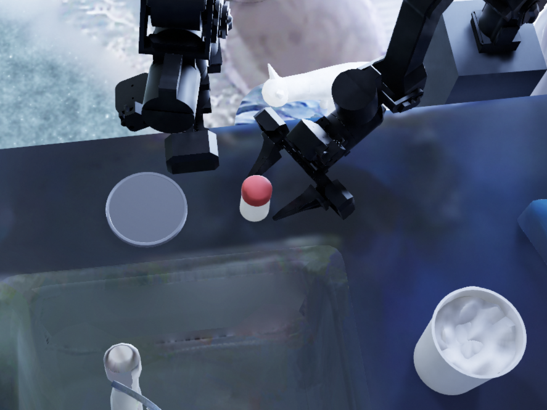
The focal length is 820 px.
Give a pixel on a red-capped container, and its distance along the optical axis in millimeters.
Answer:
[256,184], 1106 millimeters

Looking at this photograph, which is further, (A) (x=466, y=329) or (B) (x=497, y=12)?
(B) (x=497, y=12)

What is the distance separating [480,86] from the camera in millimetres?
1309

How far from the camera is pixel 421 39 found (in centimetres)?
103.3

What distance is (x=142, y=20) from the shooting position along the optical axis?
85.7 cm

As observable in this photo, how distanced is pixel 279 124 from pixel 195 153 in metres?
0.224

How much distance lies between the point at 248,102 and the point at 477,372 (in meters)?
1.305

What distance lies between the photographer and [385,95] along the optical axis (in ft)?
3.632

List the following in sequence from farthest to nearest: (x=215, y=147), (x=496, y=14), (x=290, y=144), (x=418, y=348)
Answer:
(x=496, y=14), (x=290, y=144), (x=418, y=348), (x=215, y=147)

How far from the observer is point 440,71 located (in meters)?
1.351

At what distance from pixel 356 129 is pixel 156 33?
34.3cm

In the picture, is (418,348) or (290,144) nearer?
(418,348)

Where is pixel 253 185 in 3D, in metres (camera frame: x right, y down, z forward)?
(-0.027, -0.026, 1.105)

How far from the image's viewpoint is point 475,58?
50.76 inches

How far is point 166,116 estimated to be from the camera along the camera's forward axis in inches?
34.18

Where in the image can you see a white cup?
[458, 332]

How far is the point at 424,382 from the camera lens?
1.071 meters

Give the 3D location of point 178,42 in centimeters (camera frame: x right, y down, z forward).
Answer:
(-10.0, -17.1, 86.5)

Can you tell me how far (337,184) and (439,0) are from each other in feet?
0.898
